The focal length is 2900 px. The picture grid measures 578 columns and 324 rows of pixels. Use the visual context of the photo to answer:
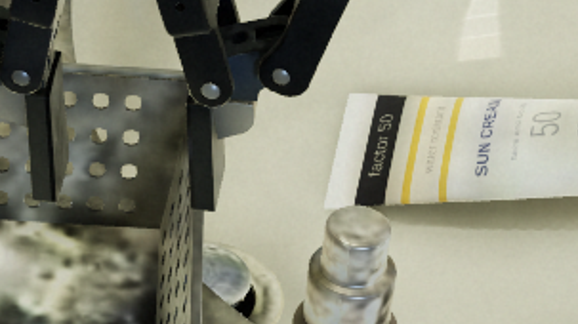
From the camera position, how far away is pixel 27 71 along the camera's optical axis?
767mm

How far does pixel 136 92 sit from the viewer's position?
896 mm

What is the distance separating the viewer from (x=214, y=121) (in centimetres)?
77.8

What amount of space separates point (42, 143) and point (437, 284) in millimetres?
382

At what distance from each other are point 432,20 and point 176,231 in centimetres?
36.9

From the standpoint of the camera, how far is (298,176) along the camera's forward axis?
1.185 m

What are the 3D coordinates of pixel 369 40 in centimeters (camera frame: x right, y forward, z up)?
(3.4, 122.3, 5.1)

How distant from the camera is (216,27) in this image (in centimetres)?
75.4

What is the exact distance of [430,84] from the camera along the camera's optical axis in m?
1.215

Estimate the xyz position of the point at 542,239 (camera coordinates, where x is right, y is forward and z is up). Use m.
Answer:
(0.101, 1.158, -0.031)

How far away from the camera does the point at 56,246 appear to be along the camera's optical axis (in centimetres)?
91.3

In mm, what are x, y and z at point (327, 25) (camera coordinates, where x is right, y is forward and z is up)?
(10, 747, 35)

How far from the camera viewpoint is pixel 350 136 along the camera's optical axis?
3.907ft

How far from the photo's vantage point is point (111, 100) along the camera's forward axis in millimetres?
898
